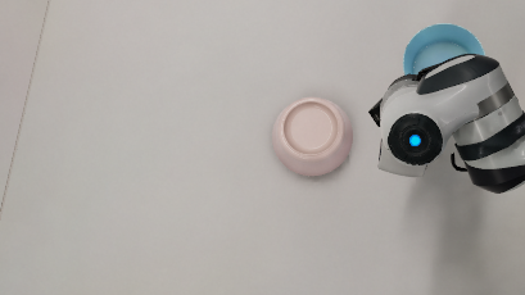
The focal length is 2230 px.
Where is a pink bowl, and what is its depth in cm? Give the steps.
Position in the image: (307, 131)
Edges: (272, 136), (352, 136)
Size in pixels = 352 - 272 = 80 px
Actual size ~ 11.8 cm
Distance from the camera = focal length * actual size / size in pixels = 2230 * 11.8 / 80 = 328.9 cm
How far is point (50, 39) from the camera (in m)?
3.342
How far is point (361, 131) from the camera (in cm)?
329.1
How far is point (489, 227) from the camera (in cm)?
324.2
